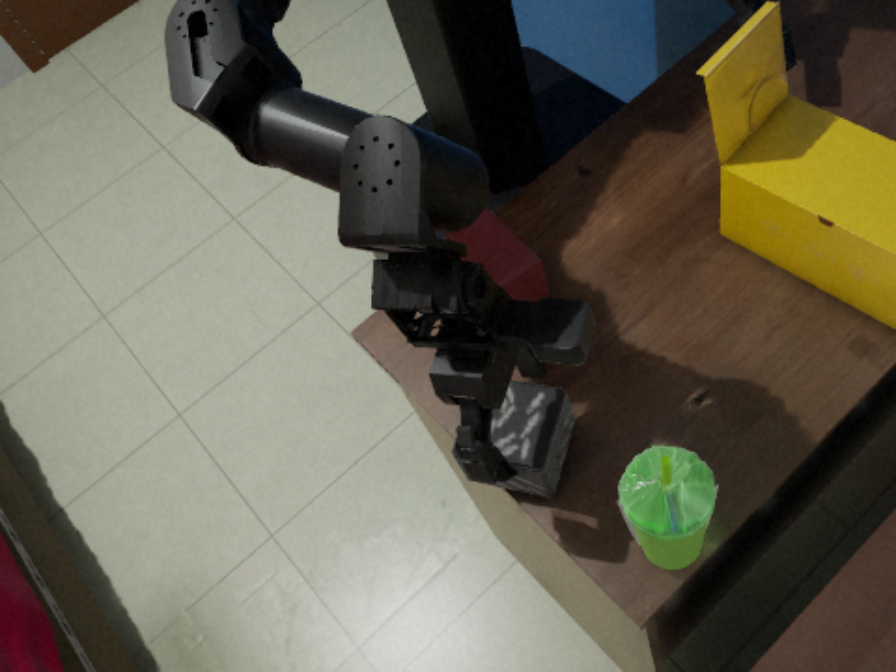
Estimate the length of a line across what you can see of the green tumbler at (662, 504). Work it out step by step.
Real span ≈ 8.2 cm
Endpoints: (618, 490), (708, 519)
Span in pixels = √((708 - 618)² + (519 - 490)²) = 95 px
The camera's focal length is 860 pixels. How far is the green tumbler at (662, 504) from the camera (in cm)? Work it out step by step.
Distance = focal length · real span / span in pixels = 860 · 8.2 / 95 = 74.2 cm
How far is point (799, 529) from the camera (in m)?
1.64
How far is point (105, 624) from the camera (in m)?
1.69
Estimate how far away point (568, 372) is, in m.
1.01
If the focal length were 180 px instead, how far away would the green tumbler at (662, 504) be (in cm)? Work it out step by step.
Distance = focal length · real span / span in pixels = 180 · 8.2 / 95 = 15.5 cm
